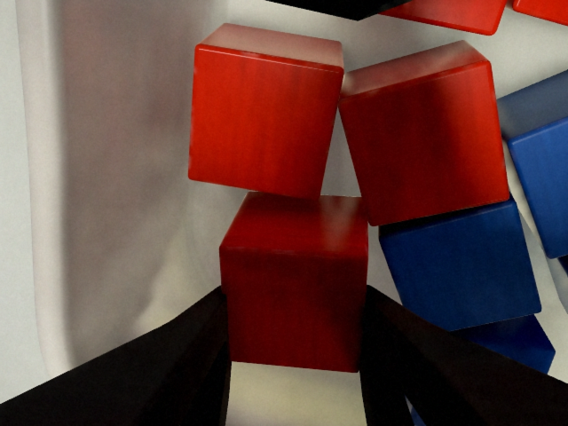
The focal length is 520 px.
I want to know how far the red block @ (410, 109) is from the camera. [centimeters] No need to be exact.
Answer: 11
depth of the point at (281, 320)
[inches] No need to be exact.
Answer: 4
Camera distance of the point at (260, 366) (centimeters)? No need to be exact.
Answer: 16
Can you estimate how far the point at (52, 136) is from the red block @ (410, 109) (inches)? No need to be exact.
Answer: 3
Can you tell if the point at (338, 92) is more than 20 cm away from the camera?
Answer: No.
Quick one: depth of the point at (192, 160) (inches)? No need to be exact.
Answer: 5
